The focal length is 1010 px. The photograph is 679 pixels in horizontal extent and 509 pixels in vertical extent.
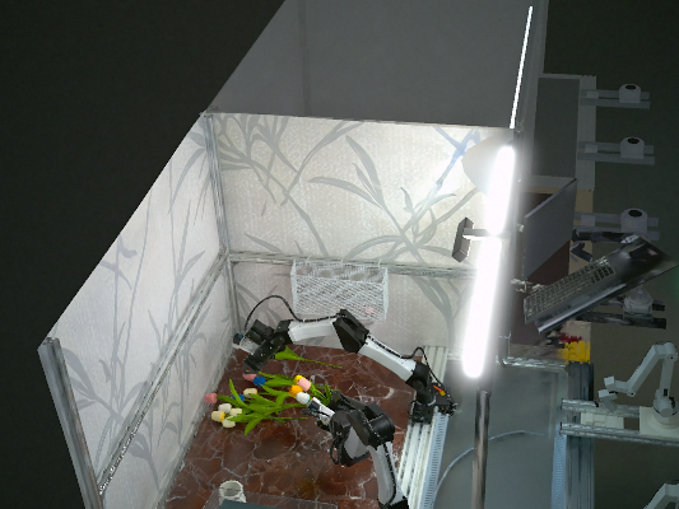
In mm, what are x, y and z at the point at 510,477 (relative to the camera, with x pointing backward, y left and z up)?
(-3215, -544, -713)

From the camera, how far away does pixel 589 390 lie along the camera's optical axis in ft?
11.605

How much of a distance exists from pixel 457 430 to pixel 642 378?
24.75 inches

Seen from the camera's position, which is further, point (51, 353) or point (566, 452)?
point (566, 452)

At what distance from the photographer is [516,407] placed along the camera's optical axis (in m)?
3.480

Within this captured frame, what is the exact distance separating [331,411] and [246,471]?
36.1 cm

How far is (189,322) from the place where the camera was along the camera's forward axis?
3.302 metres

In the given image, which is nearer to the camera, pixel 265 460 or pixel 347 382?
pixel 265 460

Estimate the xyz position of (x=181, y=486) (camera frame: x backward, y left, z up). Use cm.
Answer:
(-323.2, 50.6, -74.4)

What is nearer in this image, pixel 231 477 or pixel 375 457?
pixel 375 457

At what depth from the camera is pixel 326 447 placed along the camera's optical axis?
3351 mm

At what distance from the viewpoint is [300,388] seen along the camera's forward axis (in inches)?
126.99

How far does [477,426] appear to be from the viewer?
2247 mm

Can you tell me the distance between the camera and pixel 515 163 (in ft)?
9.977

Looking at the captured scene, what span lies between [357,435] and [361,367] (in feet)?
2.405

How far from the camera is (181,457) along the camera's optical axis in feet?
11.043

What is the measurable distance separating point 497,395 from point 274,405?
781mm

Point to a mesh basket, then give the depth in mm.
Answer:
(294,295), 3660 mm
